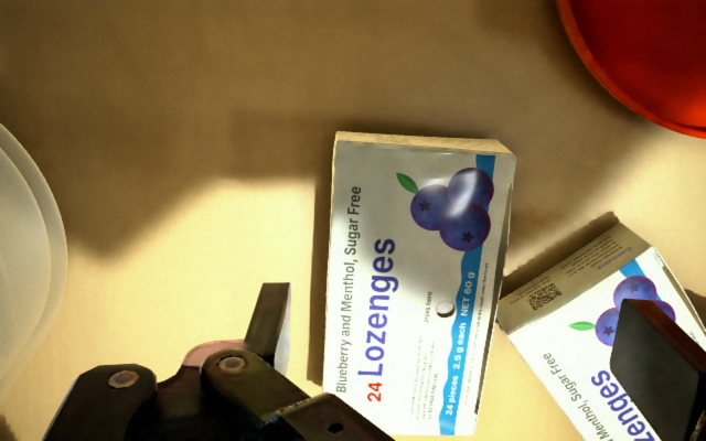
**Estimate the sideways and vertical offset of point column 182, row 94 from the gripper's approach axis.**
To center point column 182, row 94 on the tool axis, the gripper moves 3.6 inches to the left and 1.9 inches up.

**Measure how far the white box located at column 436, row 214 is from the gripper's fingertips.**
Right now, the white box located at column 436, row 214 is 2.1 inches from the gripper tips.

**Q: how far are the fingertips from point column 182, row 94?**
Point column 182, row 94 lies roughly 5.2 inches from the fingertips.

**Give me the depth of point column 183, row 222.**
In this image, the depth of point column 183, row 222 is roughly 9.9 inches.

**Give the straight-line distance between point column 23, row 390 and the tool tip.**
The distance separating point column 23, row 390 from the fingertips is 8.4 inches.

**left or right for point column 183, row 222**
To reach point column 183, row 222, the hand has to go left.

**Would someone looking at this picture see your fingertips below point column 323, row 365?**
No.

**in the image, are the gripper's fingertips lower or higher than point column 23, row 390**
In the image, the gripper's fingertips appear higher than point column 23, row 390.

